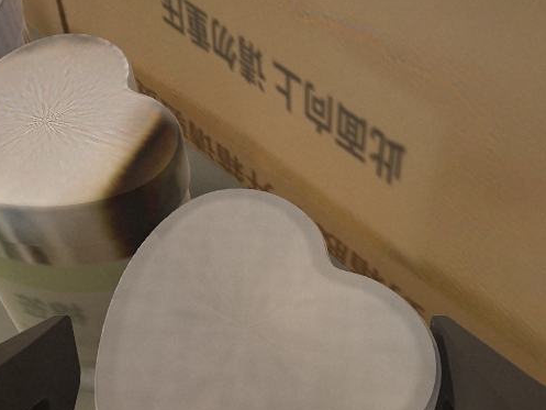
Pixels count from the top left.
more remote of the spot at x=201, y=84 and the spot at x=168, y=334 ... spot at x=201, y=84
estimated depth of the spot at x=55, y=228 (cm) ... 12.9
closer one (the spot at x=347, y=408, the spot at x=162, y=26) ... spot at x=347, y=408
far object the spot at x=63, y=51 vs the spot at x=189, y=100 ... spot at x=189, y=100
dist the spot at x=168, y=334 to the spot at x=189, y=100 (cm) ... 12.8
